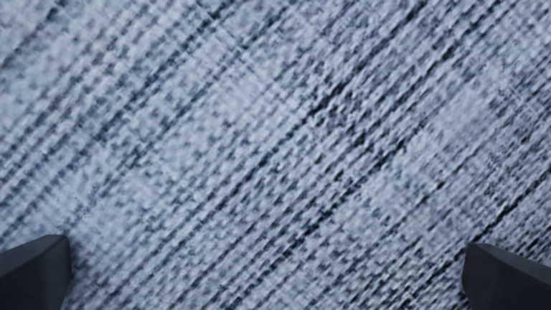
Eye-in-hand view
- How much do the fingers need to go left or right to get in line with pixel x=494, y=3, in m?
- 0.046 meters to the right
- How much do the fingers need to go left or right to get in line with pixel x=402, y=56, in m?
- 0.027 meters to the right
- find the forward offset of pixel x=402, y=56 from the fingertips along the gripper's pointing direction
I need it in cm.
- About 0.5 centimeters
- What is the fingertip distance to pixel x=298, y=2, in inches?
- About 2.2 inches
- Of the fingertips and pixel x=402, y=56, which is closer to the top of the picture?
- Pixel x=402, y=56
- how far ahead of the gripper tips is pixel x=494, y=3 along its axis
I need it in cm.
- About 0.7 centimeters
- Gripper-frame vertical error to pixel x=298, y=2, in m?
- 0.054 meters up
